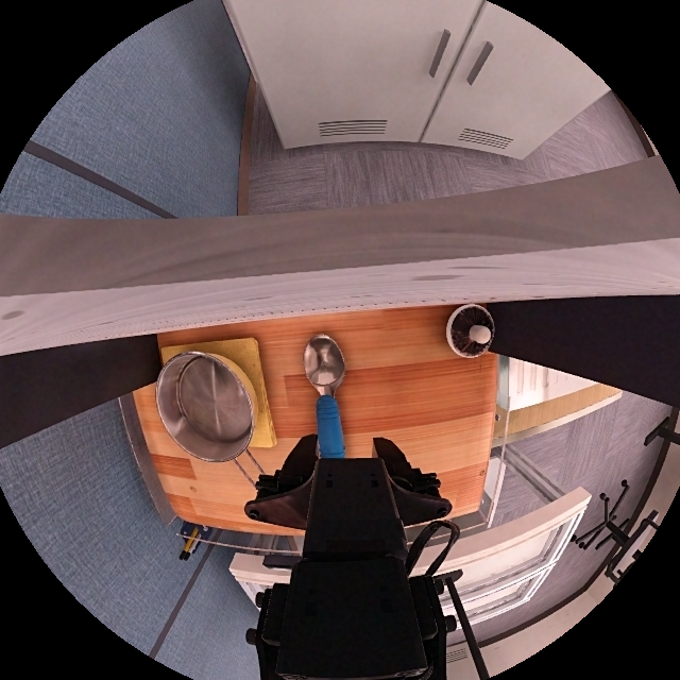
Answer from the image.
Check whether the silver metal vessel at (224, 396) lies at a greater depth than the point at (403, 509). yes
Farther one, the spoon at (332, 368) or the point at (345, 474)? spoon at (332, 368)
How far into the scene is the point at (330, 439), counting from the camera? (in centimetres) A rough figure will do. 21
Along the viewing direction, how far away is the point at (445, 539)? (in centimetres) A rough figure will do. 44
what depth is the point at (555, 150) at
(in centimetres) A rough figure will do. 65
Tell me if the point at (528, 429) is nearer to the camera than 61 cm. yes
